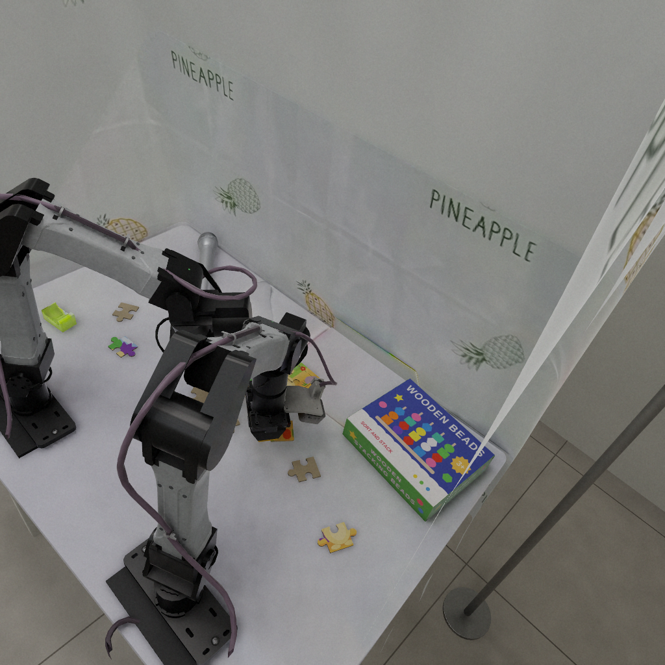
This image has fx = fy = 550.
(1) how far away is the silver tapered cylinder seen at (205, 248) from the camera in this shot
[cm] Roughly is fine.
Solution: 135
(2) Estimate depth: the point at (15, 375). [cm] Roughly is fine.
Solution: 90
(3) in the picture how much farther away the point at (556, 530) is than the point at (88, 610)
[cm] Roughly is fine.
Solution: 37
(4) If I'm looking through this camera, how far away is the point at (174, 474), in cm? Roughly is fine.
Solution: 60
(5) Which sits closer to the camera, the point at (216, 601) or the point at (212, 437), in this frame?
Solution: point at (212, 437)
